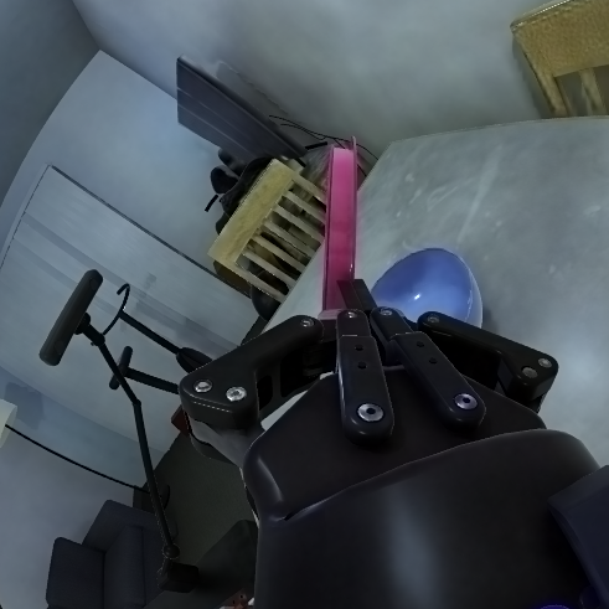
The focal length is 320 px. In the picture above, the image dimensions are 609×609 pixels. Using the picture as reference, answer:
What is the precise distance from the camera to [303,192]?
1223 mm

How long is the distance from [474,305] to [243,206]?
96.7 cm

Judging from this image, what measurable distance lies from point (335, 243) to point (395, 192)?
1.598 feet

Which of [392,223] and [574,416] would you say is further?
[392,223]

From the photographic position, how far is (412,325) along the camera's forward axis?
129mm

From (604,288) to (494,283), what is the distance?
133 mm

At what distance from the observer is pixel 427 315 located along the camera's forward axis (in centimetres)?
12.3

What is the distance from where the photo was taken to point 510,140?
0.39 metres

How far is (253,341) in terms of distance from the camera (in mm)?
107

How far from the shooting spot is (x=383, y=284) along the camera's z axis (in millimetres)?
388

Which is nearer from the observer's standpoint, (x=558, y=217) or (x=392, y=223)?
(x=558, y=217)

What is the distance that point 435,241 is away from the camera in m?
0.44

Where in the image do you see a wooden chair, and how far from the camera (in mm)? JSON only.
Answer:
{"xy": [578, 31], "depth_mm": 200}

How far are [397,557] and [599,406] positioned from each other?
0.28 meters

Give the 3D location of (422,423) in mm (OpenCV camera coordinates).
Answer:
(30, 31, 76)

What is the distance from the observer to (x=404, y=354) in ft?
0.31

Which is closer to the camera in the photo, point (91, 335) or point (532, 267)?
point (532, 267)

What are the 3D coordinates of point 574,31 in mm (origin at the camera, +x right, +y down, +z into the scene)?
(363, -339, 204)
